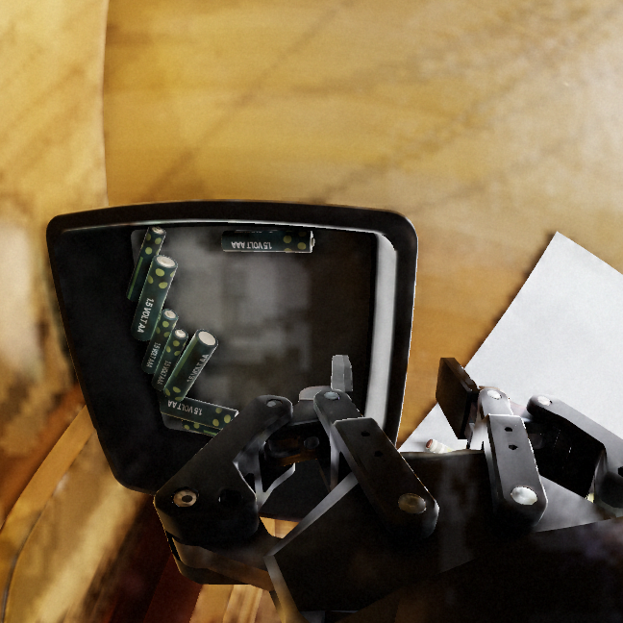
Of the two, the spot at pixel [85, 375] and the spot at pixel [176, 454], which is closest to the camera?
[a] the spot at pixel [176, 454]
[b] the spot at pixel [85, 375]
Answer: [b] the spot at pixel [85, 375]
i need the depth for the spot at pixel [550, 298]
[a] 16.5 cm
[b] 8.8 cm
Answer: [a] 16.5 cm
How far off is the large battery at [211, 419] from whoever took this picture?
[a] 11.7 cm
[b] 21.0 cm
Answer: [b] 21.0 cm
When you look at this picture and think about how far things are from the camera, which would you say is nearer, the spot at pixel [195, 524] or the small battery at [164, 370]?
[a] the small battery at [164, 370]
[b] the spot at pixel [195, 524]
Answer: [b] the spot at pixel [195, 524]
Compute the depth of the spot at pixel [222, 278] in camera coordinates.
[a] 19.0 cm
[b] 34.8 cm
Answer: [a] 19.0 cm
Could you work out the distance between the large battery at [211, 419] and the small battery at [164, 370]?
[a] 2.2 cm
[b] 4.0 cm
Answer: [b] 4.0 cm
